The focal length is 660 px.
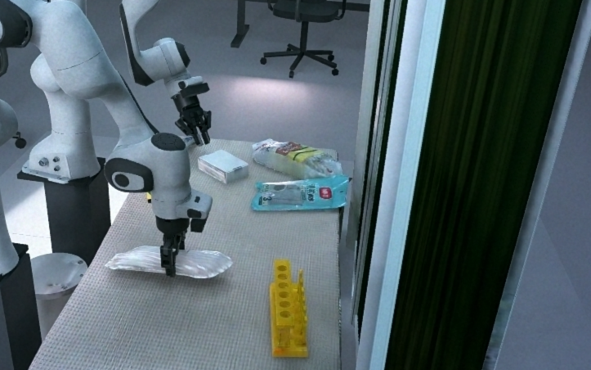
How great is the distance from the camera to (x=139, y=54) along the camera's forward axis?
1.947m

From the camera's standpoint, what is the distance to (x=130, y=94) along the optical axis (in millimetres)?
1430

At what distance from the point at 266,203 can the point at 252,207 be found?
0.144 feet

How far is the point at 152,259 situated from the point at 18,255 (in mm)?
339

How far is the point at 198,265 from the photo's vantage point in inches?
60.45

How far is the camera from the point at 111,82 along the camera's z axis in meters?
1.320

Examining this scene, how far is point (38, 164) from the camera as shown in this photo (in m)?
1.932

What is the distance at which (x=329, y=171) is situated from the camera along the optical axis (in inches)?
81.00

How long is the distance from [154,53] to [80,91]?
71.8 centimetres

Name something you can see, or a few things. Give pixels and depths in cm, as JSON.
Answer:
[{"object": "yellow test tube rack", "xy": [288, 331], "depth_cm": 136.2}, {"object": "white box", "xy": [212, 162], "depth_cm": 204.4}]

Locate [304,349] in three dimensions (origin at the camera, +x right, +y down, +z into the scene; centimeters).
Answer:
(1.9, 34.1, 138.1)

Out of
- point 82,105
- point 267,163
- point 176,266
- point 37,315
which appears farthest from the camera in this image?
point 267,163

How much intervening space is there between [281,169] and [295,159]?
0.066 metres

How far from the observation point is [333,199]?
194.3 centimetres

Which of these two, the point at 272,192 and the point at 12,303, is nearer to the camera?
the point at 12,303

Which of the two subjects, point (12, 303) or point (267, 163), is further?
point (267, 163)

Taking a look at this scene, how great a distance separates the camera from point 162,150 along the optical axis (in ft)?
4.451

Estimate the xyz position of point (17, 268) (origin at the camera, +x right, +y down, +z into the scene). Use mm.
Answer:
(-663, 200, 1583)
